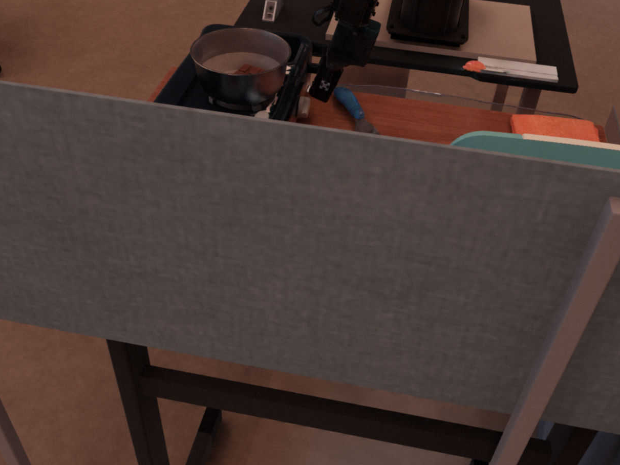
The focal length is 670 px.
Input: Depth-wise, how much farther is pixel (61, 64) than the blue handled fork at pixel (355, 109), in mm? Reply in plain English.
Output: Pixel (61, 64) is farther by 1517 mm.
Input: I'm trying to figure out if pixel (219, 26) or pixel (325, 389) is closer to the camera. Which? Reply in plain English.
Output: Pixel (219, 26), it seems.
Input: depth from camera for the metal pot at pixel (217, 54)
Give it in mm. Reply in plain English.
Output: Roughly 830 mm.
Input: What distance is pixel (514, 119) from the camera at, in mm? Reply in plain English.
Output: 862 mm, roughly.
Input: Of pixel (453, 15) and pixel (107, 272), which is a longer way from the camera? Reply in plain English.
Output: Pixel (453, 15) is further.
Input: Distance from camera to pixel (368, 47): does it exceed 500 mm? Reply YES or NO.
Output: YES
